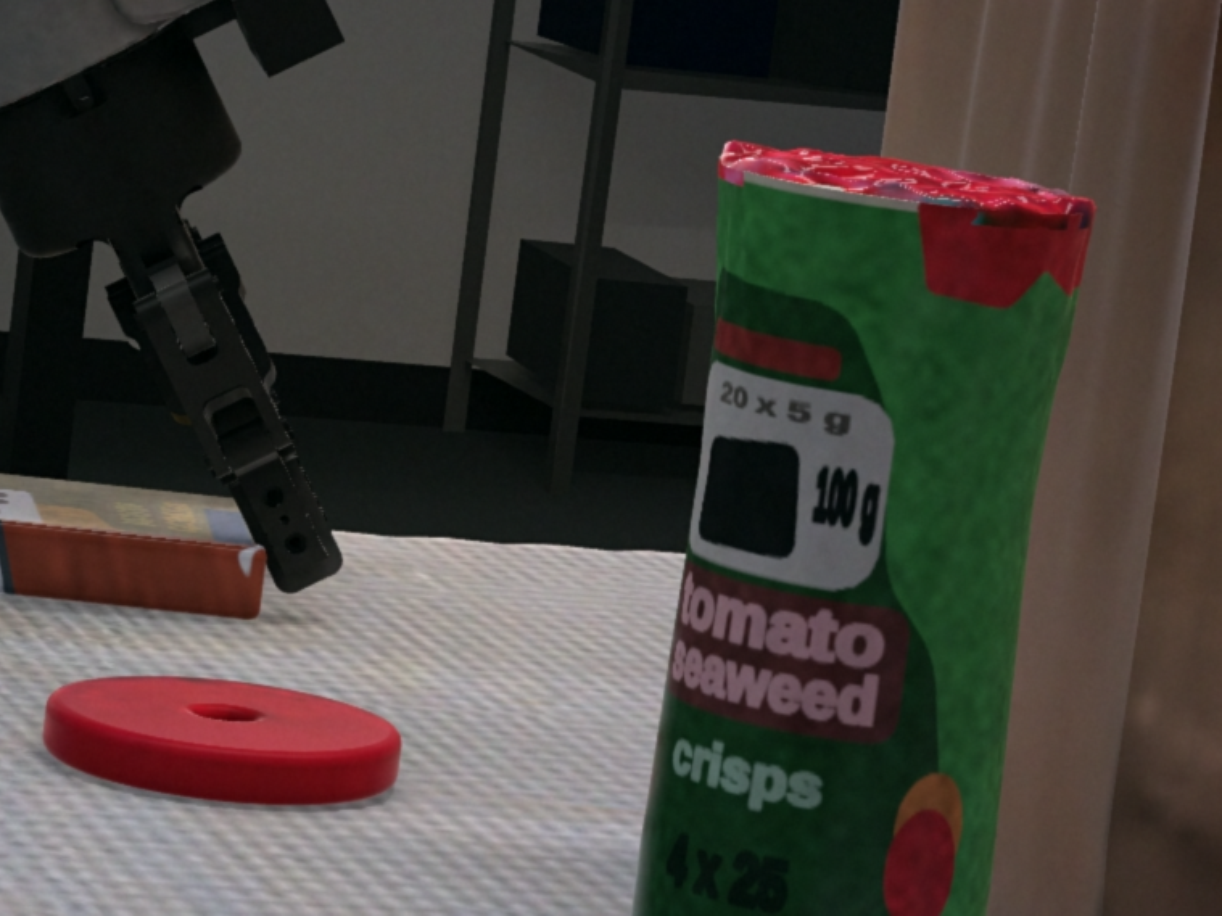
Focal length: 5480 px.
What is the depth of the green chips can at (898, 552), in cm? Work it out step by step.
Actual span ≈ 6.3 cm
Edge pixels: (689, 528), (1025, 567)
Apparent span = √((1025 − 689)² + (567 − 528)²) = 338 px
Distance from the camera = focal length × actual span ÷ apparent span = 5480 × 6.3 ÷ 338 = 102.1 cm
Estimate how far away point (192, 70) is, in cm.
164.0
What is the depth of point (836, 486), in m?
1.005
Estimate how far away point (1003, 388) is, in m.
1.007
